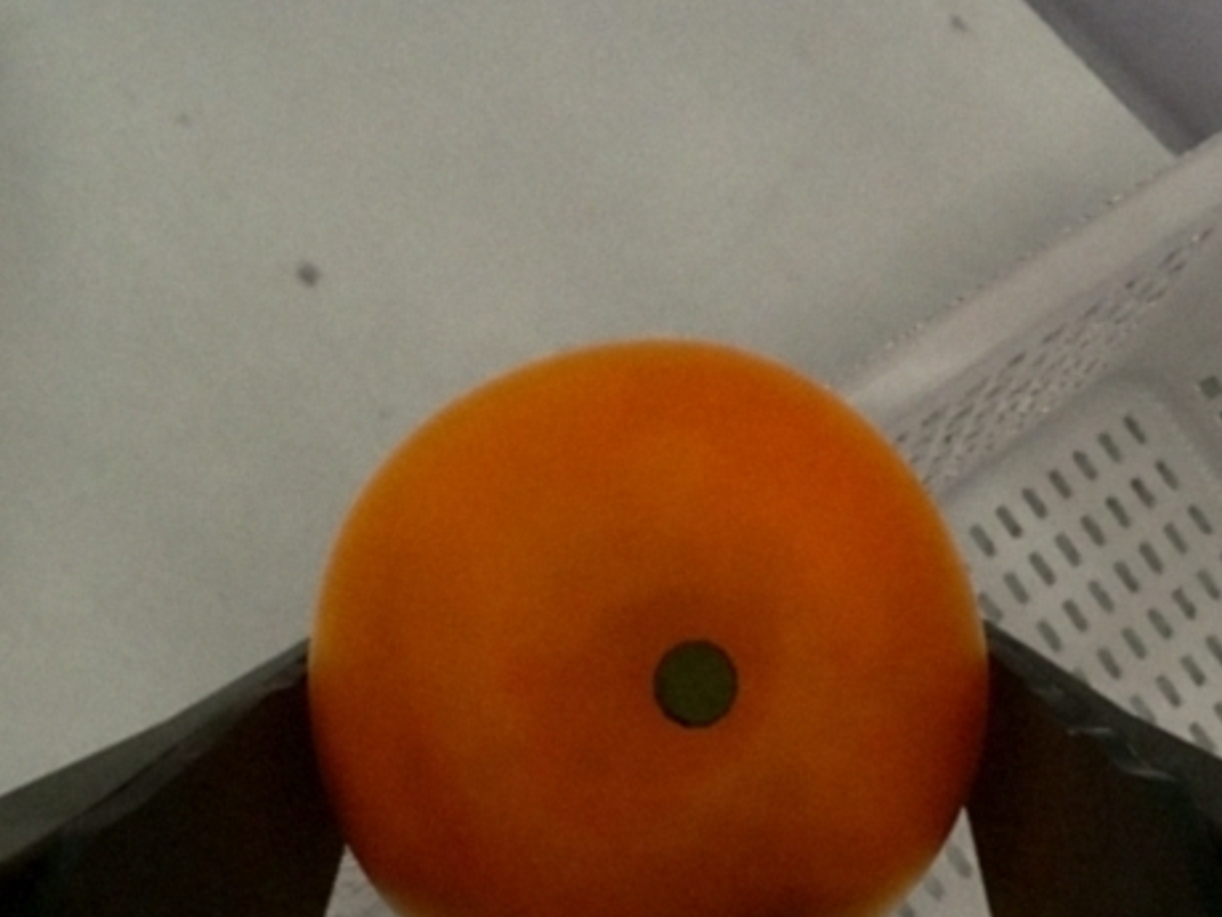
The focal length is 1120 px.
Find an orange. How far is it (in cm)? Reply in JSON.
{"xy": [567, 804], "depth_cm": 9.7}
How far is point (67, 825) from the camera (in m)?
0.081
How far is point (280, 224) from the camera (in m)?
0.310
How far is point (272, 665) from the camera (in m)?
0.122
